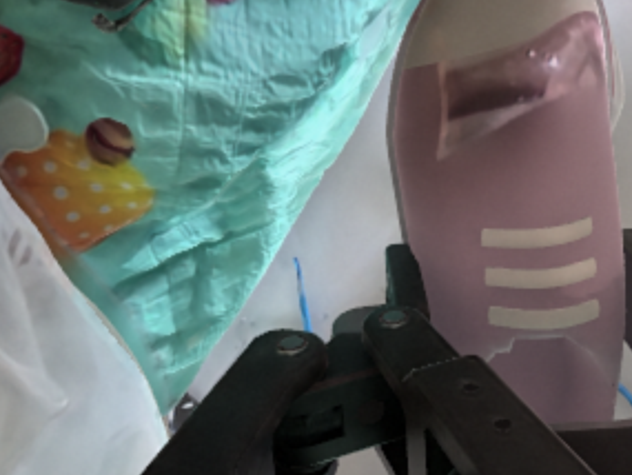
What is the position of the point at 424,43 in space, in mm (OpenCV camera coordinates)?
(24, -43, 147)

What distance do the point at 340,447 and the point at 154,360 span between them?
21.1 centimetres

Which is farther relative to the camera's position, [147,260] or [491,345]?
[147,260]

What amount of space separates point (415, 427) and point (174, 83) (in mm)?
160

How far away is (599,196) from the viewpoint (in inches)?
5.18

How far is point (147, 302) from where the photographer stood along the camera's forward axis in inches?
11.89

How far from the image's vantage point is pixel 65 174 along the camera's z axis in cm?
23.9

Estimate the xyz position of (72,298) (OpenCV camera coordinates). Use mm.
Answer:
(-83, 21, 243)

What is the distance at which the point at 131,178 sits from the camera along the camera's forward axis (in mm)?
241

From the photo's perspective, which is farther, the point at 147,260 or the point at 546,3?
the point at 147,260

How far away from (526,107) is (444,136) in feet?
0.059

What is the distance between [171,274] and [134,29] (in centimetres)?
11.3

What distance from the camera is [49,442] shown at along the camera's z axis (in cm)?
24.5

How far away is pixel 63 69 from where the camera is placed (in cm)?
23.3

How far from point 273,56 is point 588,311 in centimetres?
14.8

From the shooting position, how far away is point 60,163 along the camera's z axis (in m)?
0.237

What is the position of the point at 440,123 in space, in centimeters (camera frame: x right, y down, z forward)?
(2.7, -2.5, 14.3)

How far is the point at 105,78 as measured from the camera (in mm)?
226

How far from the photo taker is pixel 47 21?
230mm

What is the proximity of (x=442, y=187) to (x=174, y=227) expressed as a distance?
0.547ft
